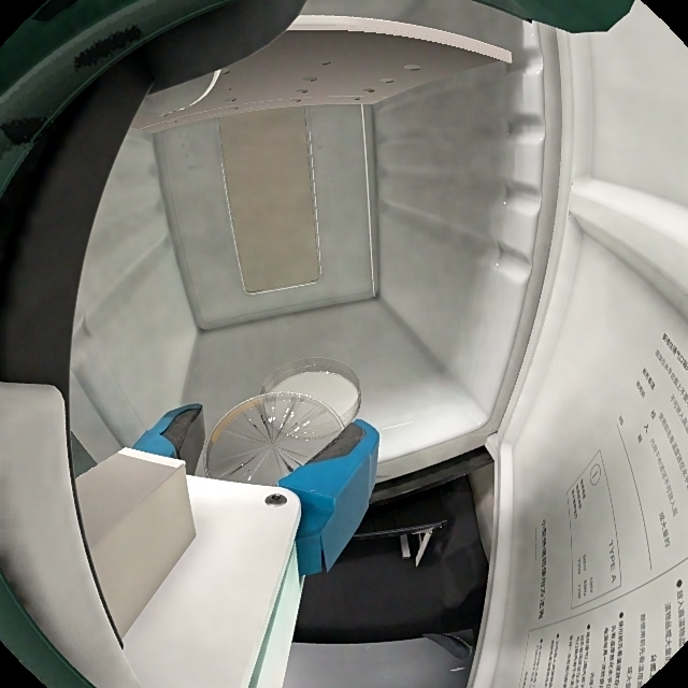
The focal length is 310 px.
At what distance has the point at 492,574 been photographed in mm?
148

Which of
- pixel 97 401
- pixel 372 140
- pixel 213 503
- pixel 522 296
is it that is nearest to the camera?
pixel 213 503

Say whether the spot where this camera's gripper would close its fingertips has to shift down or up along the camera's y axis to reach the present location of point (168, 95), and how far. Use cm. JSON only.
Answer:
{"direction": "up", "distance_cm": 8.7}

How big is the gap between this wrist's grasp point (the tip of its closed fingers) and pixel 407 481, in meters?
0.140

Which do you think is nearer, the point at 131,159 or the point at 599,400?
the point at 599,400

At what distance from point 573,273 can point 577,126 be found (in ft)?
0.248

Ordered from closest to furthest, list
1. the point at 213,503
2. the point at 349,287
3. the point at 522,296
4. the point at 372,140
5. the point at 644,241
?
the point at 644,241
the point at 213,503
the point at 522,296
the point at 372,140
the point at 349,287

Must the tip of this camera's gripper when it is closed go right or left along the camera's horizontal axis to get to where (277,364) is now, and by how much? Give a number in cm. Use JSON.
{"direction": "left", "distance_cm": 3.0}

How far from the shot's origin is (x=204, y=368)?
0.337 metres

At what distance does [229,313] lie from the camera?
40.7 cm

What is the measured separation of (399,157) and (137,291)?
285 millimetres

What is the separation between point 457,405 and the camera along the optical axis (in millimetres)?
267

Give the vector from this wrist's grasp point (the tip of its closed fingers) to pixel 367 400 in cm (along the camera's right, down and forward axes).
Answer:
(6.3, -0.3, 8.5)

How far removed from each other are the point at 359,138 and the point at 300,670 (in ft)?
1.769

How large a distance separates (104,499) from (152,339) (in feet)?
0.748

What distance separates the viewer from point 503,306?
0.199m

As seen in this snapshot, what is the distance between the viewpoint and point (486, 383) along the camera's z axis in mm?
236

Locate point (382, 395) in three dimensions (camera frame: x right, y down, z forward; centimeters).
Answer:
(3.5, 4.7, 28.6)

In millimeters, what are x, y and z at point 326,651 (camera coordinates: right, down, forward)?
(-14, 239, 159)

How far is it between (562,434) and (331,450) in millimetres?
112

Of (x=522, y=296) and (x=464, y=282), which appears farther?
(x=464, y=282)

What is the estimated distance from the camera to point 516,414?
194 mm

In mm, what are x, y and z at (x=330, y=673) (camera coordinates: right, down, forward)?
(-10, 250, 142)

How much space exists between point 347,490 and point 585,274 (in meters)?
0.142

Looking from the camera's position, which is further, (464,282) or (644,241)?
(464,282)

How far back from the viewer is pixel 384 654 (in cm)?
15.5

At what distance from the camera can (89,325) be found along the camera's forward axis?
146 mm
